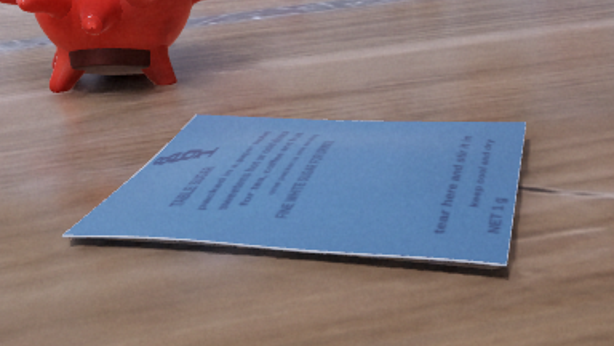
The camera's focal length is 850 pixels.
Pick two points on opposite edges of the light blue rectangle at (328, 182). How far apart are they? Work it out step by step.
Physical size: about 7.6 cm
Opposite edges: (141, 168), (516, 196)
Size in pixels = sqrt((516 - 141)^2 + (196 - 168)^2) = 376 px
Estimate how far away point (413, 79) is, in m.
0.238
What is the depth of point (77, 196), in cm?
17.6
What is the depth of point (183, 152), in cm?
18.6
